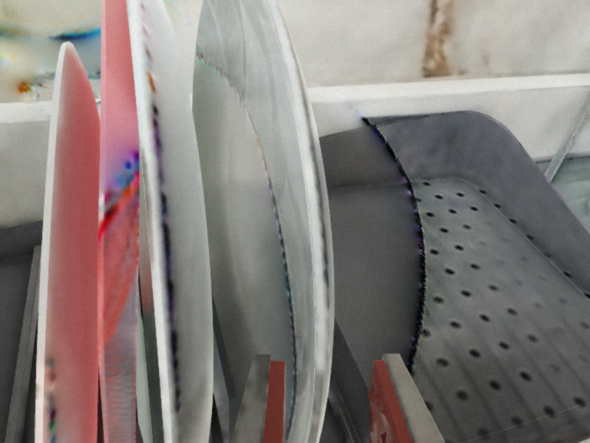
How far do I shift left or right to line up with point (x=571, y=412)?
Right: 12.7 centimetres.
Which way must you shift to be aligned with point (x=589, y=274): left or right?
Right.
How much farther forward along the gripper's axis is point (x=443, y=304) than the fingertips?
16.4 centimetres.
which way to nudge the arm for point (x=443, y=304), left or right
Right.
